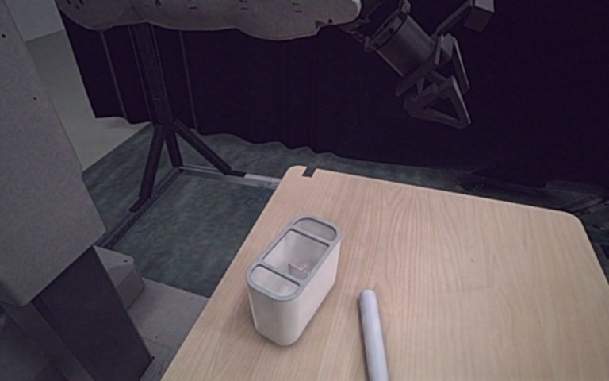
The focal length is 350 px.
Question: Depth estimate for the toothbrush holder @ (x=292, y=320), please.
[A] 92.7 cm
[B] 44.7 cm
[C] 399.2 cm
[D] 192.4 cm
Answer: B

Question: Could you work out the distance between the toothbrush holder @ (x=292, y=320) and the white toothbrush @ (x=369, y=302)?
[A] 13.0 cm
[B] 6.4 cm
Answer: A

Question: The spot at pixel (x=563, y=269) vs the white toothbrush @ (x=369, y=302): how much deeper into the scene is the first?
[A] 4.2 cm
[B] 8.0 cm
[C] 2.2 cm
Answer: B

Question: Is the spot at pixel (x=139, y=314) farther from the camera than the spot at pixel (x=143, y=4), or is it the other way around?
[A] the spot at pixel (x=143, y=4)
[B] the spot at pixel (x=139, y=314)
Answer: B

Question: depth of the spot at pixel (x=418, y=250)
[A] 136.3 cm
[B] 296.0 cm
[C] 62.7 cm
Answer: C

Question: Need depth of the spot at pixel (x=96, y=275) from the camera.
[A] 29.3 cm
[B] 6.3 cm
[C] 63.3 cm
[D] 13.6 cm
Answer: C

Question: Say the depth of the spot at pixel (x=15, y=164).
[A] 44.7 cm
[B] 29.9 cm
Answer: A

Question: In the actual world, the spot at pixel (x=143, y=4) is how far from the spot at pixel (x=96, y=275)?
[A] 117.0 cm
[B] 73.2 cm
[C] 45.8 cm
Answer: C

